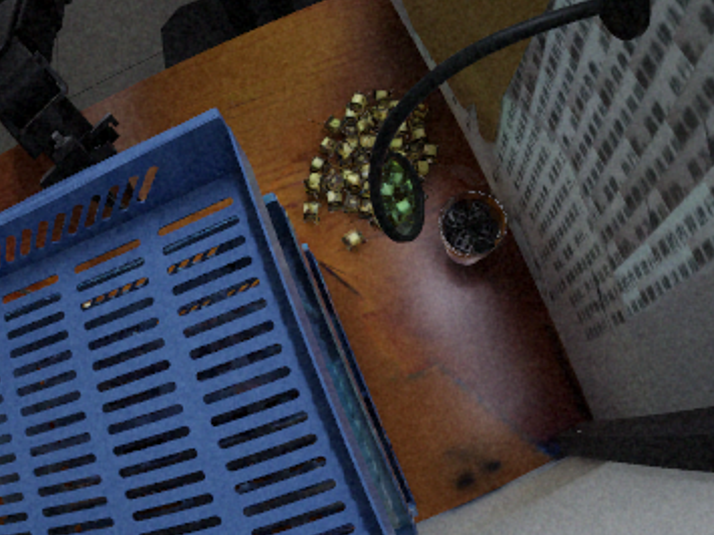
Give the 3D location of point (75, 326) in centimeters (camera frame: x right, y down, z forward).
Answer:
(-17.5, 4.3, 31.0)

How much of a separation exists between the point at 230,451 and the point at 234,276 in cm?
10.0

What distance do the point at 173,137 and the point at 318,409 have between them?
16.4 cm

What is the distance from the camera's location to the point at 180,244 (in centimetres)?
38.3

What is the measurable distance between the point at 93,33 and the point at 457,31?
1796 mm

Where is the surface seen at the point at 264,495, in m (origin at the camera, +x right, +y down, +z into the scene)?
(-0.047, 0.123, 0.271)

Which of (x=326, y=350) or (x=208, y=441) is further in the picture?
(x=326, y=350)

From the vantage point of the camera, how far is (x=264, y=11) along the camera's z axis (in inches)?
51.34

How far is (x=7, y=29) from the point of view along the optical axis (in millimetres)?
452

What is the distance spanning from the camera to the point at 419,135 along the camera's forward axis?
1.839ft

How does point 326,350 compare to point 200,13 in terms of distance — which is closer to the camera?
point 326,350

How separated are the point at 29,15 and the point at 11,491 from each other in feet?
1.670

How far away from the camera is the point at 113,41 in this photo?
1.685m

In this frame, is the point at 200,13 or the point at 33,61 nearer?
the point at 33,61

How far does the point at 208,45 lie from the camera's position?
50.91 inches

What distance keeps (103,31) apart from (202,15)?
2.159 ft

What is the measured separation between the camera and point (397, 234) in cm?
32.8

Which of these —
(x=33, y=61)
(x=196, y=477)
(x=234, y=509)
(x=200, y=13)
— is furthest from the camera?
(x=200, y=13)

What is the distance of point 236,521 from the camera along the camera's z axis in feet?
0.876

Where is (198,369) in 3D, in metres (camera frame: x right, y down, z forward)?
(-0.088, 0.059, 0.294)

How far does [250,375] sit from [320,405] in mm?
42

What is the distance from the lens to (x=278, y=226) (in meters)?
0.422

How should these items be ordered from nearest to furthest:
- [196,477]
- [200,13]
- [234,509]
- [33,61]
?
[234,509]
[196,477]
[33,61]
[200,13]
